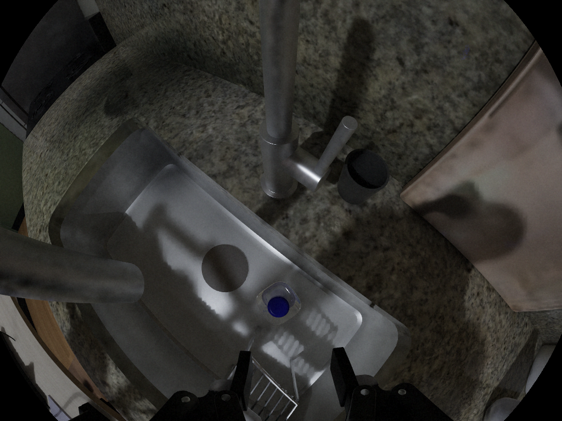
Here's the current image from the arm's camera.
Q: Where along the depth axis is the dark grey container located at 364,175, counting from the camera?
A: 10.9 inches
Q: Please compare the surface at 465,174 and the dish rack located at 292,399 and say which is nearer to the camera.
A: The surface at 465,174
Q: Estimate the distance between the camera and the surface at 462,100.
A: 5.1 inches
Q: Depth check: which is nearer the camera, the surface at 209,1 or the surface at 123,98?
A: The surface at 209,1
